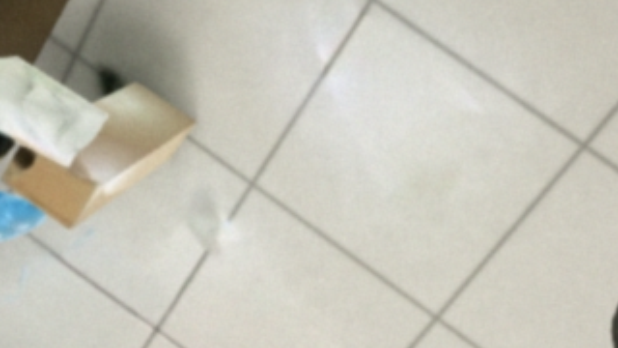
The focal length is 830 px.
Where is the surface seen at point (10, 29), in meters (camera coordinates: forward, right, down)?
(0.989, -0.358, -0.173)

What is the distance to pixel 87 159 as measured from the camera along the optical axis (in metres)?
0.895

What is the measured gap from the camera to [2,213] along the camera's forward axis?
100.1 centimetres

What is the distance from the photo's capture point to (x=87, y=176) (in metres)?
0.870

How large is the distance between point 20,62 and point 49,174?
0.484ft

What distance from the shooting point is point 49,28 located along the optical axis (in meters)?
1.084

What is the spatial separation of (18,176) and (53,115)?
160mm

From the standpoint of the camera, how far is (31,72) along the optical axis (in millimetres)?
773

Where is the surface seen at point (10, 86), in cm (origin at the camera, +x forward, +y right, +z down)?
(75.5, -27.3, -8.0)

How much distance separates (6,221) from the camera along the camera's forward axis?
3.338 ft

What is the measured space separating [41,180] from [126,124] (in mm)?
140

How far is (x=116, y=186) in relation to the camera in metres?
0.940

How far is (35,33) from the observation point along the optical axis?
3.476 ft

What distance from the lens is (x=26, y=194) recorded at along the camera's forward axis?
89.9 cm

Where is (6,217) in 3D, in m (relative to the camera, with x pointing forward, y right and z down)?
(1.007, -0.366, 0.052)
